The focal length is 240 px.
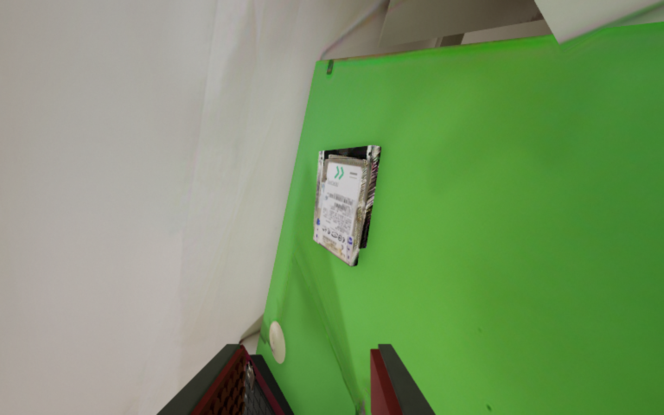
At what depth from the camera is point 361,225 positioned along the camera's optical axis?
217mm

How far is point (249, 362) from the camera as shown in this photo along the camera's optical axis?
34.3cm

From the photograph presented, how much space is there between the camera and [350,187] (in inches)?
8.74

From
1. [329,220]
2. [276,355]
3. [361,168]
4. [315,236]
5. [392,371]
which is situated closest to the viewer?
[392,371]

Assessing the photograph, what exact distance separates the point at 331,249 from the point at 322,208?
4.5 cm

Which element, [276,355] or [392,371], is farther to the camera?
[276,355]

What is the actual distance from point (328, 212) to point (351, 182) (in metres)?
0.04

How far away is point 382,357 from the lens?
0.08 meters

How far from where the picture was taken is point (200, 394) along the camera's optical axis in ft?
0.20

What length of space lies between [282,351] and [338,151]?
309 millimetres

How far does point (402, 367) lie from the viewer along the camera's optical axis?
0.07m

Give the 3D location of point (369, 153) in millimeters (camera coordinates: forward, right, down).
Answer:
(210, 33, -48)

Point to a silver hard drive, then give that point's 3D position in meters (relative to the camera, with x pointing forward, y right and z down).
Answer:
(333, 233), at (0.243, 0.001, 0.026)

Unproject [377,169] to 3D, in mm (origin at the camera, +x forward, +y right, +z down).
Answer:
(213, 40, -33)

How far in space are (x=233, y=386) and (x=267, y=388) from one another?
1.127 feet

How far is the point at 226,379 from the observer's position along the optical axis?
0.227 ft

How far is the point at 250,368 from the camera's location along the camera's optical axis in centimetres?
33.6

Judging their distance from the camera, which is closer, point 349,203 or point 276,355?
point 349,203
